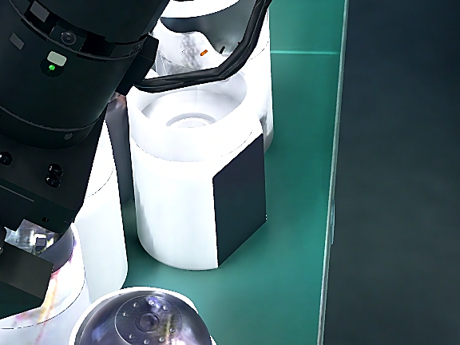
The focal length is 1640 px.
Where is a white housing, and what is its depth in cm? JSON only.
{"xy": [216, 209], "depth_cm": 109.9}
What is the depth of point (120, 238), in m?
1.102
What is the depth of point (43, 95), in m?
0.582
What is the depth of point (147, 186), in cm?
110.3
